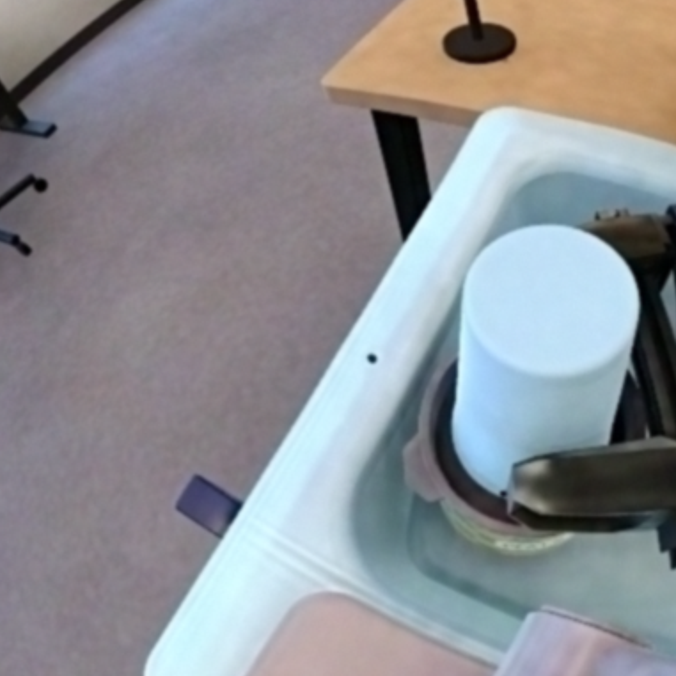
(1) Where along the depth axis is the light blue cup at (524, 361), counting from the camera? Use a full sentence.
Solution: Along the camera's viewing axis, the light blue cup at (524, 361) is 0.085 metres out.
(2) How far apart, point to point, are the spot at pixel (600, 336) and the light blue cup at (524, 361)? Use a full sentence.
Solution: The spot at pixel (600, 336) and the light blue cup at (524, 361) are 0.014 metres apart.
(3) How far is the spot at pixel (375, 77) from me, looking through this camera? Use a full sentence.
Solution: The image puts the spot at pixel (375, 77) at a depth of 0.441 metres.
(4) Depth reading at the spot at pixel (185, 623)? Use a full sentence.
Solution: From where the picture was taken, the spot at pixel (185, 623) is about 0.136 metres away.
